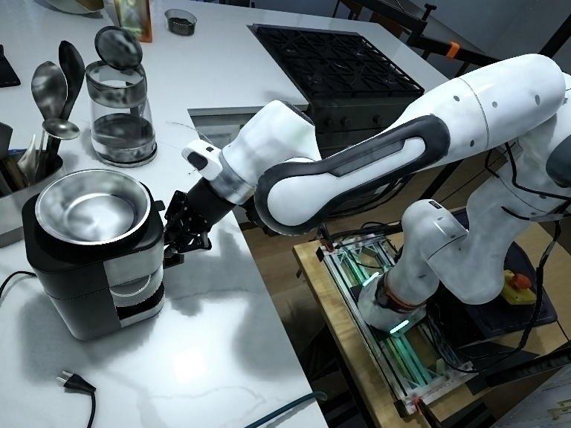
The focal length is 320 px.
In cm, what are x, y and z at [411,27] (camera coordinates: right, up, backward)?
(27.8, 41.2, -70.9)

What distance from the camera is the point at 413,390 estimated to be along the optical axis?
839 millimetres

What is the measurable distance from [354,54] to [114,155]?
4.625ft

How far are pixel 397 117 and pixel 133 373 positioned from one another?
1.540 m

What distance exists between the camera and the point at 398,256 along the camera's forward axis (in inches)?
42.23

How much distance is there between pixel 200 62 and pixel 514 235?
124.3 cm

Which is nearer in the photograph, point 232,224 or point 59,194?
point 59,194

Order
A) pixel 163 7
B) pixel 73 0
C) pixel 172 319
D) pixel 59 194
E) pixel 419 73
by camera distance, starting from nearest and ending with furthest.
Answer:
pixel 59 194 → pixel 172 319 → pixel 73 0 → pixel 163 7 → pixel 419 73

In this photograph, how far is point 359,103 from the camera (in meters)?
1.441

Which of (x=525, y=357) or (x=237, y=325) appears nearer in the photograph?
(x=237, y=325)

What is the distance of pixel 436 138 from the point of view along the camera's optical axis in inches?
15.33

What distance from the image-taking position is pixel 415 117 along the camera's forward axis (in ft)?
1.314

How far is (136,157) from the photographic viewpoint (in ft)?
2.772

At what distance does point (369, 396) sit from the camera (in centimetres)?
83.7

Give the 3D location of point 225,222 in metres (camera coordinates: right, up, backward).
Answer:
(-0.155, -0.022, -0.831)

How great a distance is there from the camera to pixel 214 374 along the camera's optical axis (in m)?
0.600

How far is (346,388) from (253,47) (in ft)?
5.565

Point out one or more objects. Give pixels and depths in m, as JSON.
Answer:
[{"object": "black spoon", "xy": [68, 56], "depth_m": 0.607}, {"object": "clear kettle", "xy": [120, 89], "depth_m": 0.703}, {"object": "large steel spoon", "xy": [46, 87], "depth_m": 0.602}]
